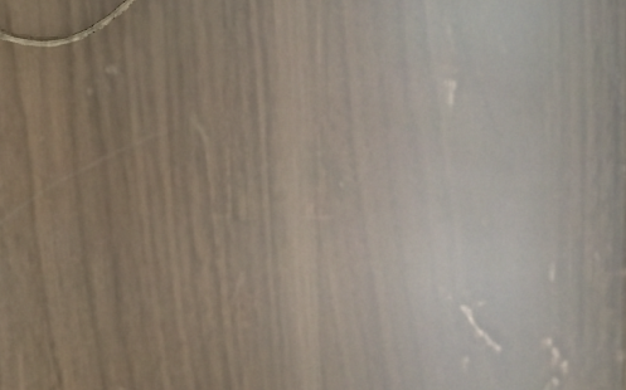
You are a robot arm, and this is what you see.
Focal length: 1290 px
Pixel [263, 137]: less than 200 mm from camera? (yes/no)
No.
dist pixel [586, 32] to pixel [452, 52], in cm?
4.3 cm.
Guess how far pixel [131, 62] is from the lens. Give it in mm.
425 mm.
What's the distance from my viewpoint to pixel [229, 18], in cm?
42.0 cm.
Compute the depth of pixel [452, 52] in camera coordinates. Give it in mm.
419 mm.
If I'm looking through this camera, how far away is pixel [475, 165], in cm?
42.7 cm.
